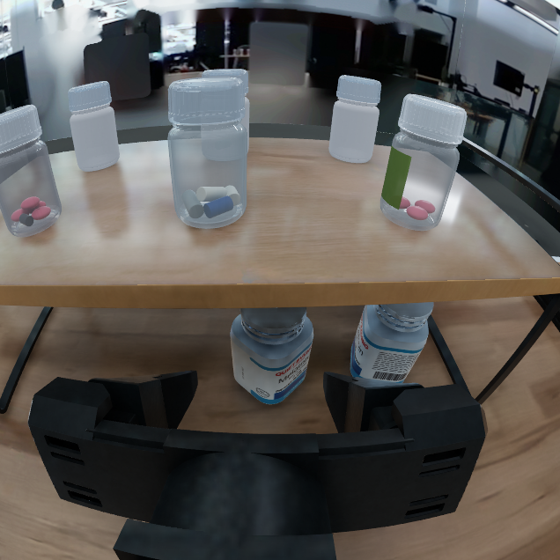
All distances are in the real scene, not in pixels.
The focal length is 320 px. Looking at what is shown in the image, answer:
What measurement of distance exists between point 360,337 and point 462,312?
0.167 meters

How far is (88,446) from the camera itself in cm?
9.2

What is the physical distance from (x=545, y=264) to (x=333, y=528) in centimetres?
16.9

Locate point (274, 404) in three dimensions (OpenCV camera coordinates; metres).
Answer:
(-0.004, 0.094, 0.232)

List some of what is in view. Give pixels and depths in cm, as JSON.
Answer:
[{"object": "wooden shelf", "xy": [315, 242], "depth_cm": 13.5}, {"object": "small white medicine bottle", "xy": [98, 141], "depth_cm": 18.4}]

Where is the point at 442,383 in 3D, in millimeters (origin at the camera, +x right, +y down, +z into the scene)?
(142, 91, 248)

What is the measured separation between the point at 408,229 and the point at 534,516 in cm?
24.4

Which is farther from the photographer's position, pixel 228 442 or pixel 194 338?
pixel 194 338

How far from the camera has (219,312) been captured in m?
0.303

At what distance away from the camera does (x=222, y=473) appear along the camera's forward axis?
77 millimetres

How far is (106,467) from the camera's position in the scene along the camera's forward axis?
0.308ft

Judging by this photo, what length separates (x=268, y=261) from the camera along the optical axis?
123 millimetres

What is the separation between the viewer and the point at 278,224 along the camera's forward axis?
0.476 feet

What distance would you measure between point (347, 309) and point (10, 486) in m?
0.340

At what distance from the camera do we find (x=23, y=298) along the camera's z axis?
107 mm

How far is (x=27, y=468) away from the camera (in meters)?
0.159

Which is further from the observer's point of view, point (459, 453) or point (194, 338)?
point (194, 338)

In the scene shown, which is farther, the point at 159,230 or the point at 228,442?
the point at 159,230
